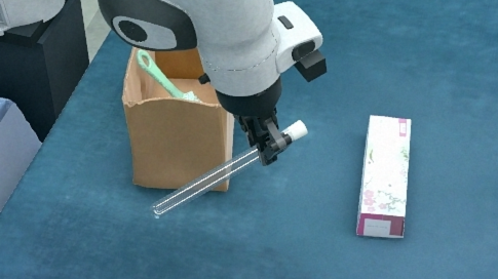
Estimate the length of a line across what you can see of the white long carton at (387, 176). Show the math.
True size ≈ 6.1 cm
Opposite edges: (362, 175), (407, 178)
Size in the image = √((407 - 362)² + (178 - 175)²) = 45 px
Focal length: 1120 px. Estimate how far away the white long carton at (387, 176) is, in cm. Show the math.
Depth = focal length · true size / size in the image = 1120 · 6.1 / 45 = 151.8 cm
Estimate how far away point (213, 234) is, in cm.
148.3
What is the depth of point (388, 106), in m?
1.676
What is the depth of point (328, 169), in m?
1.577
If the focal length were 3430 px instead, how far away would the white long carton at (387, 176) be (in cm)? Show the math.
Depth = focal length · true size / size in the image = 3430 · 6.1 / 45 = 465.0 cm
